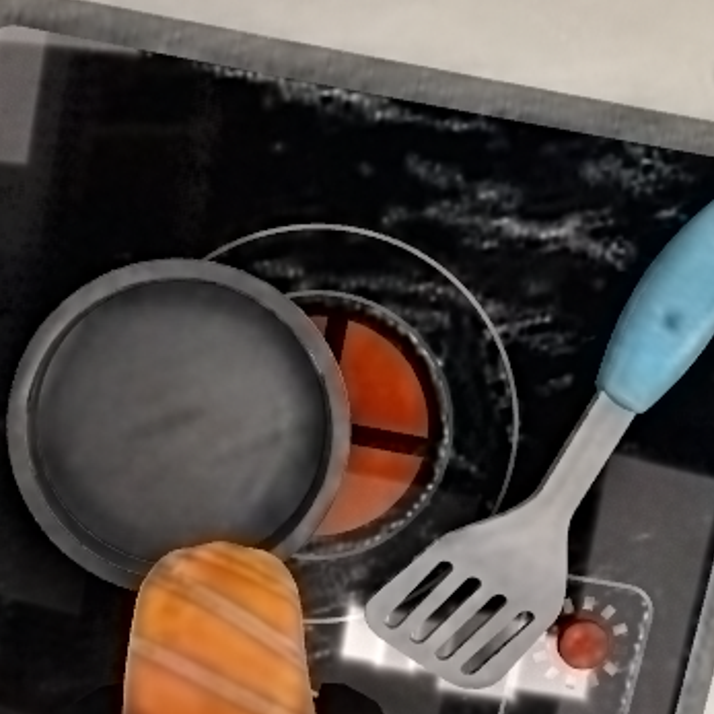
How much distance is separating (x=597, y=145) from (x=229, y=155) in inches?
3.16

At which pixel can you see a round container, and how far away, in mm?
[159,394], 175 mm

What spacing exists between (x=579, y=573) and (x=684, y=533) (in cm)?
2.5

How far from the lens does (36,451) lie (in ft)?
0.561

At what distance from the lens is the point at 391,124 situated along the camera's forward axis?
0.198m

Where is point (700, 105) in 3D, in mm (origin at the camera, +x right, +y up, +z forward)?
(75, 56, 210)

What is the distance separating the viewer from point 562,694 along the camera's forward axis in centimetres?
21.7

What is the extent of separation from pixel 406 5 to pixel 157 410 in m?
0.104

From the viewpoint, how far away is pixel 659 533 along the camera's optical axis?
216mm

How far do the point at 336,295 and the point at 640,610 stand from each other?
0.335 feet

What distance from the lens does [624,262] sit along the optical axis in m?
0.207

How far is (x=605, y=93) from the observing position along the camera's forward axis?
0.207m

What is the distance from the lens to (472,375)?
20.6cm

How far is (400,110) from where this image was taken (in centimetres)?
19.8

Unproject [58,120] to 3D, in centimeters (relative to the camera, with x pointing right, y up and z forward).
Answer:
(-6.5, 5.1, 18.9)

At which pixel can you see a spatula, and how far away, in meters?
(700, 258), 0.200 meters
